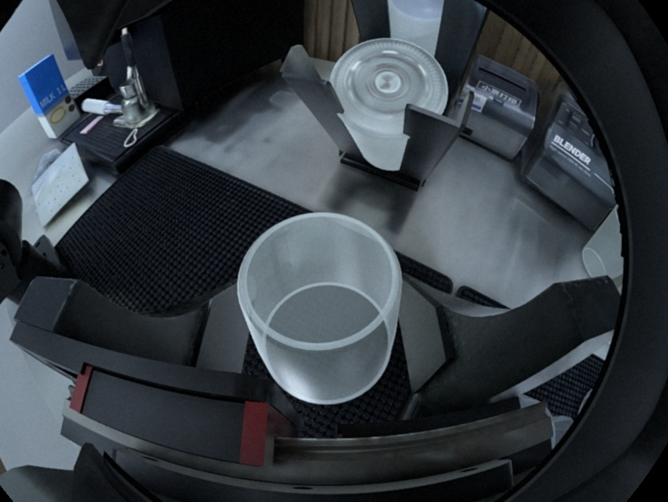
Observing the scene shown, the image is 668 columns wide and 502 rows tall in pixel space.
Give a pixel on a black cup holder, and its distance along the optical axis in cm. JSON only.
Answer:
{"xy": [457, 40], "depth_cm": 17.3}

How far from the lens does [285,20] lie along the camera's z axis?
1.377 feet

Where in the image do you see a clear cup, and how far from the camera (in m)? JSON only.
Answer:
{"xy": [324, 271], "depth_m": 0.107}

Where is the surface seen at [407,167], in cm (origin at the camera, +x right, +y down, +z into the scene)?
(8.0, -8.9, 28.1)

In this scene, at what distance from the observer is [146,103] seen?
313 millimetres

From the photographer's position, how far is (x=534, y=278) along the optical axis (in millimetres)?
277

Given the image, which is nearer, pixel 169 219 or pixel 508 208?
pixel 169 219

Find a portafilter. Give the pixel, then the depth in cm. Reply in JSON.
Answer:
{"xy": [127, 108], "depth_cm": 31.2}

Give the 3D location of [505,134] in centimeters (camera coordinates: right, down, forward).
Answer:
(27.8, -18.4, 35.9)

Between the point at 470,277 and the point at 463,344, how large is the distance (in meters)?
0.225

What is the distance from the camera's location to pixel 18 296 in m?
0.130

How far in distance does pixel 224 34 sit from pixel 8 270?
1.457 feet

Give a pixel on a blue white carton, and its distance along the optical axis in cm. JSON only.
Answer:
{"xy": [44, 100], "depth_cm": 29.7}

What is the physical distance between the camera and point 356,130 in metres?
0.187

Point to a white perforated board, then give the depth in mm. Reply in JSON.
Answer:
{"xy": [52, 201], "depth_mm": 264}

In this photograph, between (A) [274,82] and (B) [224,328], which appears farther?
(A) [274,82]

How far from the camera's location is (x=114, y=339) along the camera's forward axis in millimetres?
45

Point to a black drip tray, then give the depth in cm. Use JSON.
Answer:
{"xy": [110, 144], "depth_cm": 31.9}

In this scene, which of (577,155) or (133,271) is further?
(577,155)

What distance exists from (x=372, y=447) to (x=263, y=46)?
23.21 inches

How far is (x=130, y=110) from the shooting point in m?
0.316

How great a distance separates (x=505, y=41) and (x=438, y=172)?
35.8 centimetres

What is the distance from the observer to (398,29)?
20.1 cm
